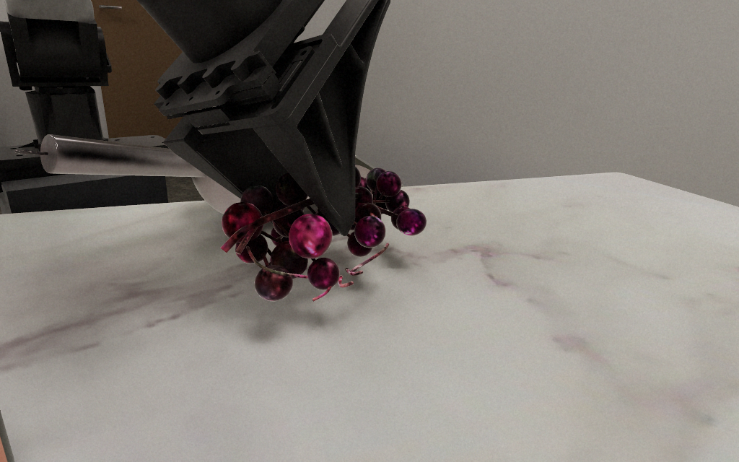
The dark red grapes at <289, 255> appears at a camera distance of 22.2 cm.
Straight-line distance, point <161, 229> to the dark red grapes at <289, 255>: 17.5 cm.
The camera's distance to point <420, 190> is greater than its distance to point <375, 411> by 29.4 cm.
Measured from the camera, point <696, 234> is 38.9 cm away.
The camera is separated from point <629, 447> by 17.3 cm.
